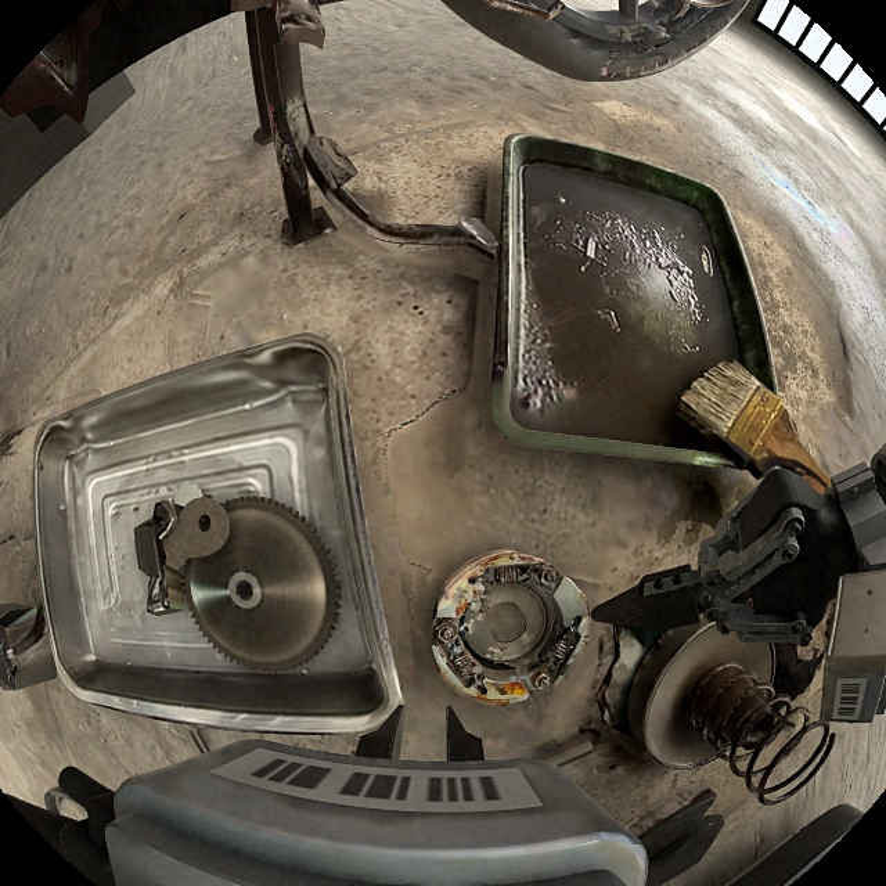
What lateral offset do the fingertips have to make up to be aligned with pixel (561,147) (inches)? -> Roughly 4.6 in right for pixel (561,147).
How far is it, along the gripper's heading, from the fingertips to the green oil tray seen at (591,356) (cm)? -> Around 10.4 cm forward.
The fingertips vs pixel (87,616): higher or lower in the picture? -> In the picture, the fingertips appear lower than pixel (87,616).
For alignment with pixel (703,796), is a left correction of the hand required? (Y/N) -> N.
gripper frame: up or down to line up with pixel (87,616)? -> It's down in the gripper's frame.
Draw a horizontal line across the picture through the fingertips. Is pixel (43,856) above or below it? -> In the picture, pixel (43,856) is below the fingertips.
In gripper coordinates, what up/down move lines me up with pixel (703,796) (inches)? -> You'd move 7.5 in down.
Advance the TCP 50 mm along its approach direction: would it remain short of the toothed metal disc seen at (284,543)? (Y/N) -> Y.
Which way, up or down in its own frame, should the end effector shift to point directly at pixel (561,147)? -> It's up in the gripper's frame.
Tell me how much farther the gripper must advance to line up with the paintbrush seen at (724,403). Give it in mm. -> Something like 75 mm.
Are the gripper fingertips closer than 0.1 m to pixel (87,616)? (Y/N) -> N.
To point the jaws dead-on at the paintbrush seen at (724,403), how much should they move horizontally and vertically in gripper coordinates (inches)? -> Go 8.2 in right and 5.8 in up.
